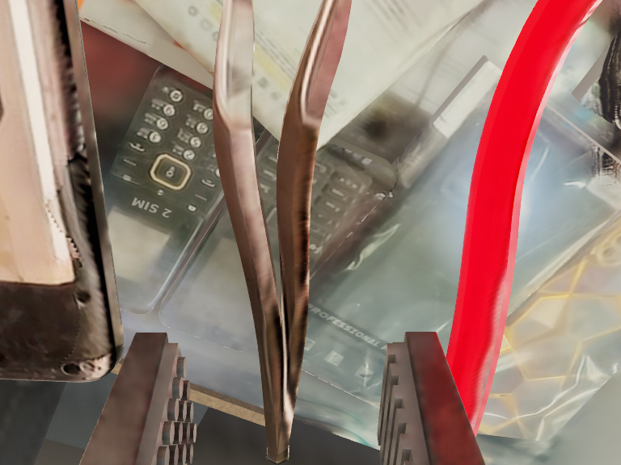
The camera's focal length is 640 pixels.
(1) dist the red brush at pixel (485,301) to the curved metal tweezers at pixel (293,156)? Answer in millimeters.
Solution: 43 millimetres
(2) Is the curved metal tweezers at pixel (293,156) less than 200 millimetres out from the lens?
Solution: yep
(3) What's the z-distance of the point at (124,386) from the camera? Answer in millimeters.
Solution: 89 millimetres
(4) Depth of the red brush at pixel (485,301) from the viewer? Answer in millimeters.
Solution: 112 millimetres
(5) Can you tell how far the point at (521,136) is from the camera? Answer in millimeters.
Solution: 95 millimetres
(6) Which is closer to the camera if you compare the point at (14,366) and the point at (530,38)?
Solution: the point at (530,38)
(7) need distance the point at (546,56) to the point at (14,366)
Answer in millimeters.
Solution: 107 millimetres
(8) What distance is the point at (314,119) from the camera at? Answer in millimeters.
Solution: 97 millimetres
